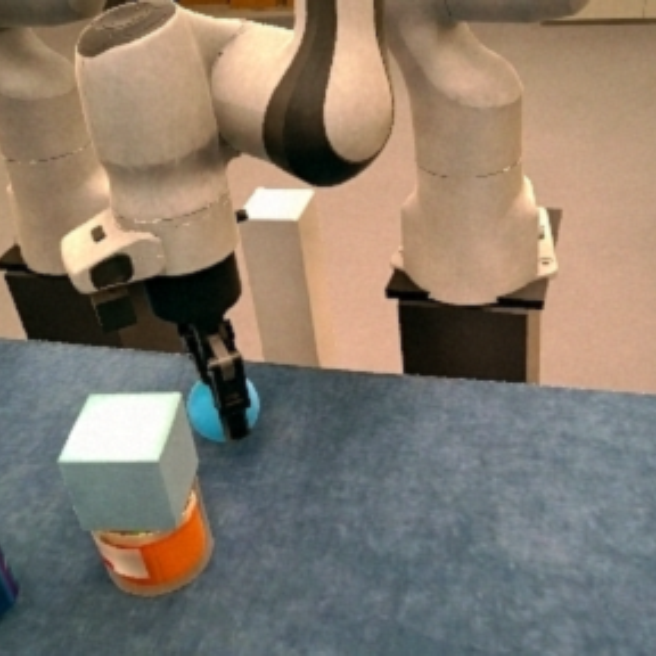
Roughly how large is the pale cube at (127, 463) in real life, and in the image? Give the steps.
True span ≈ 9.7 cm
Edge pixels: (127, 394), (127, 530)
Span in pixels = 530 − 394 = 136 px
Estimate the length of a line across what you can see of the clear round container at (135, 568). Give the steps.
True span ≈ 8.1 cm
Edge pixels: (107, 571), (212, 539)
Span in pixels = √((212 − 107)² + (571 − 539)²) = 110 px
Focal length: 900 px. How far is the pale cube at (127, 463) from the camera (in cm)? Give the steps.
Depth = focal length × true span / span in pixels = 900 × 9.7 / 136 = 64.2 cm
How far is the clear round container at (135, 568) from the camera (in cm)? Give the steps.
Depth = focal length × true span / span in pixels = 900 × 8.1 / 110 = 66.3 cm
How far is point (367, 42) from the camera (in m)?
0.598
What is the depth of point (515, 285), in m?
0.956
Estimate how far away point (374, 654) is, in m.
0.621
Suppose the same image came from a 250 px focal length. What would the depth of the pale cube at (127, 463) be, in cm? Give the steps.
Depth = focal length × true span / span in pixels = 250 × 9.7 / 136 = 17.8 cm
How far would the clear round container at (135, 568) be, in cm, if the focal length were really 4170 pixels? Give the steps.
Depth = focal length × true span / span in pixels = 4170 × 8.1 / 110 = 307.1 cm
